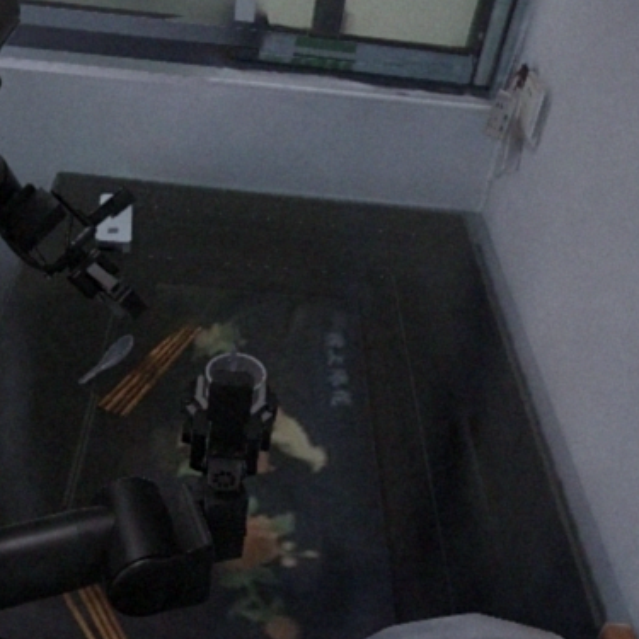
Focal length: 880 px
need distance the point at (239, 537) to the point at (101, 610)
Report lengths in m. A rough figure will do. Return JSON.
=> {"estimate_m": 0.2}
Tell me which of the point at (525, 74) and the point at (239, 537) is more distant from the lens. Return JSON.
=> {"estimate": "point at (525, 74)"}
is the camera less than 3 m away from the point at (193, 334)
Return JSON.
=> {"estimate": true}
The point at (0, 45) further away than the point at (91, 285)? Return JSON.
=> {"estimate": false}
Does the point at (101, 610) sit beyond the 1.5 m mark from the camera? Return JSON.
=> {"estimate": false}
Is the point at (142, 384) less than 3 m from the camera? Return JSON.
=> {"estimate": true}
